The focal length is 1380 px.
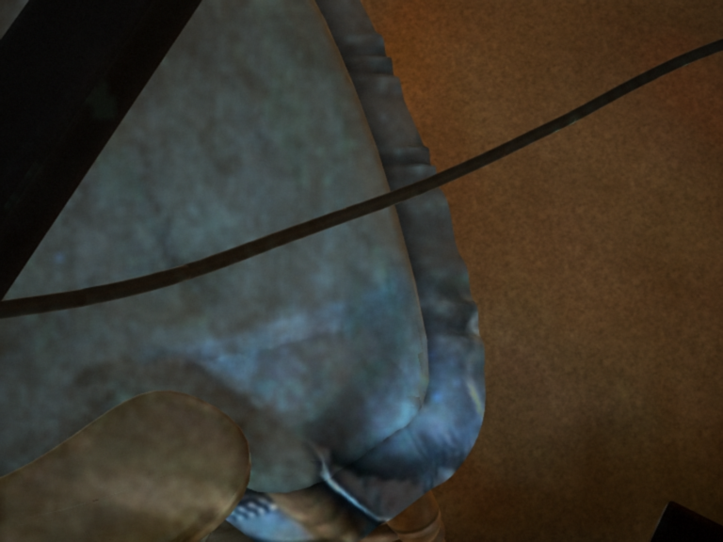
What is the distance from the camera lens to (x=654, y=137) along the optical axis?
1.33 meters

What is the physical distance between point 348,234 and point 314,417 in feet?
0.35

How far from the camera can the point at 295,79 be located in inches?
32.16

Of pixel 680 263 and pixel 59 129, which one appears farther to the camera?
pixel 680 263

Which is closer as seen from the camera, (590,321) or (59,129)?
(59,129)

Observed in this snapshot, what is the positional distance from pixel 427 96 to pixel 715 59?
0.28 metres

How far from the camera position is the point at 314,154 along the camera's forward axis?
31.42 inches

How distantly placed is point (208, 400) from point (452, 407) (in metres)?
0.14

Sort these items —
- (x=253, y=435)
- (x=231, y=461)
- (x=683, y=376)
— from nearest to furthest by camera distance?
1. (x=231, y=461)
2. (x=253, y=435)
3. (x=683, y=376)

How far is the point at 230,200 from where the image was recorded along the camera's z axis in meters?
0.79

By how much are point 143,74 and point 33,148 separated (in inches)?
1.23

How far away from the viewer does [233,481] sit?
0.52 meters

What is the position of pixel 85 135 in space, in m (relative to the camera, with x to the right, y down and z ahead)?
(-0.050, -0.024, 0.249)

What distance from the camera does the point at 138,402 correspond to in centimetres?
53.2

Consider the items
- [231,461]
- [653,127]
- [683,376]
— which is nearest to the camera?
[231,461]

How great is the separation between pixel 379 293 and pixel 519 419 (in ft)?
1.63

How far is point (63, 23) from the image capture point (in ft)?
0.81

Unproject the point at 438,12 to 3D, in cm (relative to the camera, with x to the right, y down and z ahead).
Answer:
(7.7, -25.9, 138.6)

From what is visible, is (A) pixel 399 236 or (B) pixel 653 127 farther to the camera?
(B) pixel 653 127

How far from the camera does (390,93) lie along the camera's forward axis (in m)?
0.87

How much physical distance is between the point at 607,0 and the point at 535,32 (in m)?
0.08

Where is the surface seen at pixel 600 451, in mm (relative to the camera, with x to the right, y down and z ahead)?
(211, 159, 1222)

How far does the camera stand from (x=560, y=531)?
1199 mm
